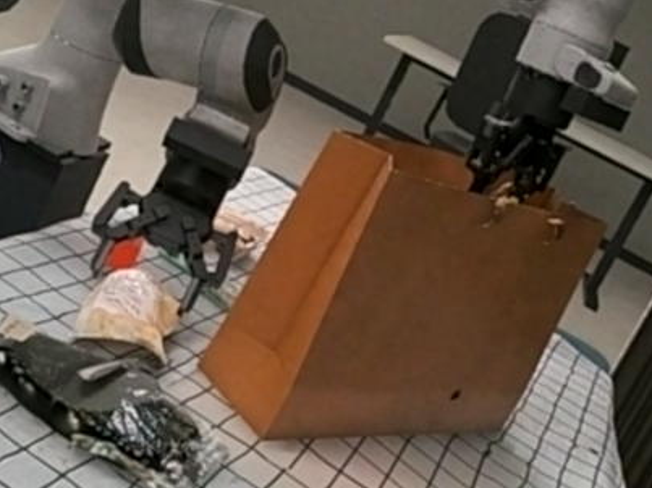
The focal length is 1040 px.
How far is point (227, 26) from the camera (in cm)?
108.0
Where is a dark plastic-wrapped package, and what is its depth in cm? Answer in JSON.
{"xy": [15, 357], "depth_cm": 84.2}
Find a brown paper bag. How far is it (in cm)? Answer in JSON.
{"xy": [398, 281], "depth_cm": 98.3}
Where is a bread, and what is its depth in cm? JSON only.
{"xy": [135, 299], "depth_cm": 99.7}
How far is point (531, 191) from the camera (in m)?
1.153
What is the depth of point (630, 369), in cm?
214.2
